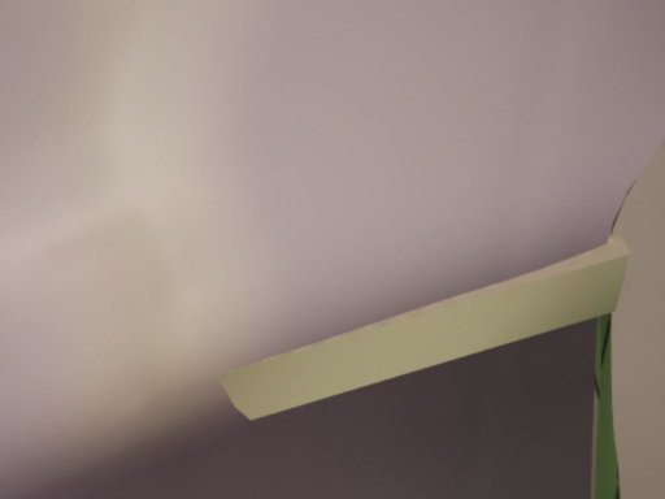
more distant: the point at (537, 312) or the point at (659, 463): The point at (659, 463)
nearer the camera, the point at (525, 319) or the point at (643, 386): The point at (525, 319)
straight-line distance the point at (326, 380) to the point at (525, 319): 5 centimeters
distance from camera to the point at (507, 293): 56 centimeters
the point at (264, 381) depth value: 55 centimeters
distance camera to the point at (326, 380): 56 centimeters
